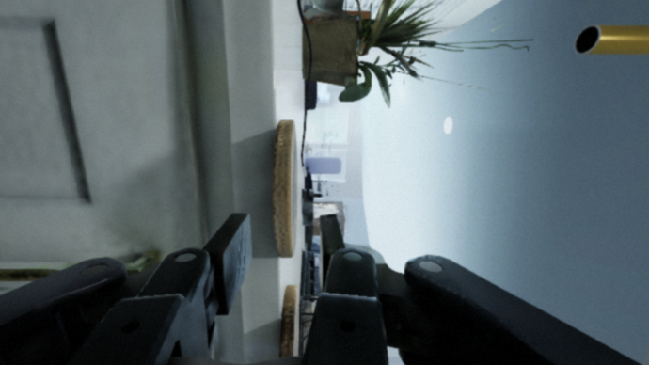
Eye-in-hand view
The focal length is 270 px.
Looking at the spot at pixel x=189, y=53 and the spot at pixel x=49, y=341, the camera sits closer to the spot at pixel x=49, y=341.
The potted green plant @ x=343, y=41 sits 70.7 cm from the camera.
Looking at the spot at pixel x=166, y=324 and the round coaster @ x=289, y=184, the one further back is the round coaster @ x=289, y=184.
